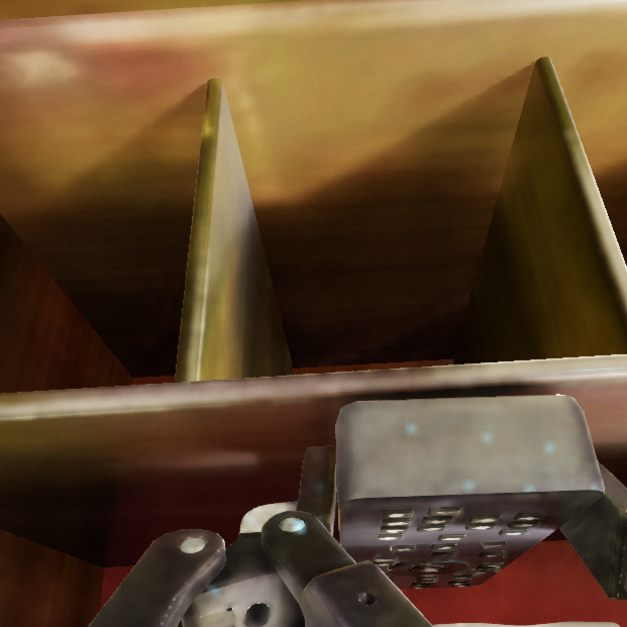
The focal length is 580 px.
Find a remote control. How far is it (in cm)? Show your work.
Location: (412, 507)
Endpoints: (337, 496), (604, 487)
Apparent size = sqrt((604 - 337)**2 + (496 - 487)**2) = 267 px
Physical size ~ 5.6 cm
Depth = focal length * physical size / apparent size = 580 * 5.6 / 267 = 12.2 cm
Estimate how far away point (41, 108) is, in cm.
22.3
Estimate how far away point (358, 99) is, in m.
0.23
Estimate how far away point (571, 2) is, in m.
0.20
